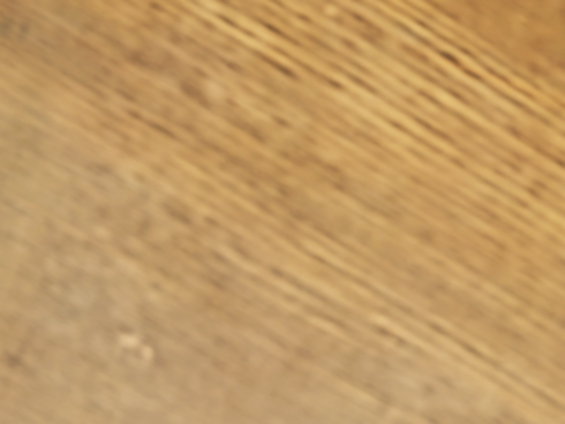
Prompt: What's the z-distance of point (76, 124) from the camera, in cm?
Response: Its depth is about 27.0 centimetres.

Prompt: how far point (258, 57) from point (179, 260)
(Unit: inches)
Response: Estimated: 1.5 inches.

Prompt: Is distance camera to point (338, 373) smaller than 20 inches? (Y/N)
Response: Y.

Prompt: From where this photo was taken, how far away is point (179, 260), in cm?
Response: Somewhere near 27.2 centimetres.

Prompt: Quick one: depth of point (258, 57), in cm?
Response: That's 26.9 centimetres.

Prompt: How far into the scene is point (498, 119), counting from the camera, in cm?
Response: It's 26.9 centimetres away.

